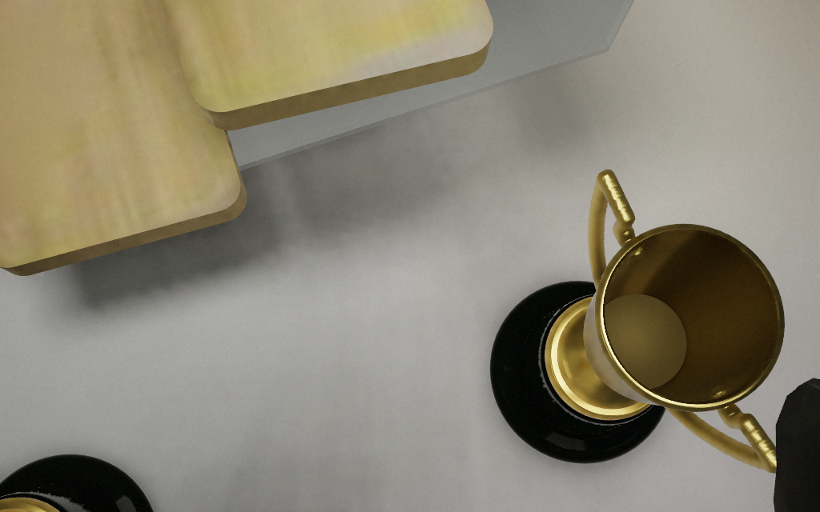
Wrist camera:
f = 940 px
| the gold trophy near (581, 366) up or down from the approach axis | down |
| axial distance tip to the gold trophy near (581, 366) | 12.3 centimeters |
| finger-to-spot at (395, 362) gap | 17.8 centimeters |
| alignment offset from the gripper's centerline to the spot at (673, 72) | right: 8.2 centimeters, down: 1.6 centimeters |
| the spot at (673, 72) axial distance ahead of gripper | 20.7 centimeters |
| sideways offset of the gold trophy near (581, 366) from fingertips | right: 4.5 centimeters |
